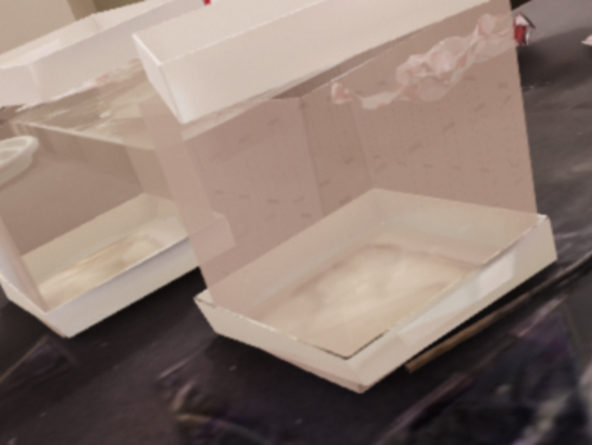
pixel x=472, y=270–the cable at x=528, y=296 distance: 2.2 centimetres
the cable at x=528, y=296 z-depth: 28.6 centimetres
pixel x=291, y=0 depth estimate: 33.2 centimetres
